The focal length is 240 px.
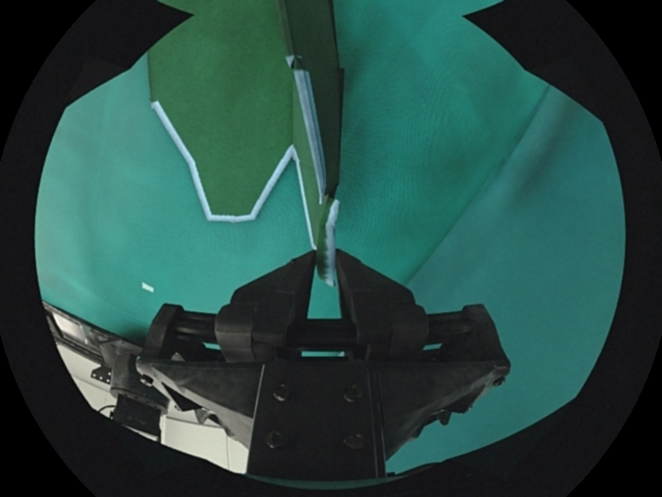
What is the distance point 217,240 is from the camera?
0.262 meters

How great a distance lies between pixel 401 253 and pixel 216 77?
32.3 cm

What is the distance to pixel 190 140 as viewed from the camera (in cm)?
18.8

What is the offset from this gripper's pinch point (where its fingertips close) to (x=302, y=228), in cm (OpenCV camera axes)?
(-3.1, -2.8, 11.4)

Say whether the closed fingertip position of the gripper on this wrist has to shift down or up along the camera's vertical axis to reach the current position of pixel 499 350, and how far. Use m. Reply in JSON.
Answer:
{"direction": "down", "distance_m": 0.038}

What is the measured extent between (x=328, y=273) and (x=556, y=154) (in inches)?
14.47

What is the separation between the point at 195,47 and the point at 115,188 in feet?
0.590

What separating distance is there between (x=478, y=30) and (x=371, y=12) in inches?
6.04

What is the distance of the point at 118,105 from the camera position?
0.141 m

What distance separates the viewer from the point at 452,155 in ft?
0.868

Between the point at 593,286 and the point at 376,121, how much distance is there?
317 millimetres

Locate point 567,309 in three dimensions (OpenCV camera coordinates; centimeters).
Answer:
(27.4, 7.0, 16.8)

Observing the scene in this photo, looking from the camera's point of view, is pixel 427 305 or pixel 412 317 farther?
pixel 427 305

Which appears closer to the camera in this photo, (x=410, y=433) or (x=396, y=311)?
(x=410, y=433)

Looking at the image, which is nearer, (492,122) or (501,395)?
(501,395)

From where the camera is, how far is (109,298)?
26.4 cm

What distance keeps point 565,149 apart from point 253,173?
424 mm

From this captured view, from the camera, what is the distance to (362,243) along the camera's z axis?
1.028 ft

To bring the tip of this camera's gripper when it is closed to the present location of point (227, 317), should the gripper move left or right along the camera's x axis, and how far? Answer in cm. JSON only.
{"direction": "left", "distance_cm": 3.3}

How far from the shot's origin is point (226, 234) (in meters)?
0.261

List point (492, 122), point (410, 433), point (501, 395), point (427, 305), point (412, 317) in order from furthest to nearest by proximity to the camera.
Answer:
1. point (427, 305)
2. point (492, 122)
3. point (501, 395)
4. point (412, 317)
5. point (410, 433)

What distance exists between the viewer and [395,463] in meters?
0.265

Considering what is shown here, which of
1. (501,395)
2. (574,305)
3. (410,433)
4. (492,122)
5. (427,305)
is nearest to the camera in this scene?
(410,433)

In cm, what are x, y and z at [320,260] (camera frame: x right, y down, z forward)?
(-0.7, 0.8, 15.3)

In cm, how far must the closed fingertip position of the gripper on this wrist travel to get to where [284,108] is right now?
14.6

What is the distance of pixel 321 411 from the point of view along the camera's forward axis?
44 mm

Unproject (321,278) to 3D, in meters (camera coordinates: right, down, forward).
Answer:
(-0.007, 0.021, 0.164)
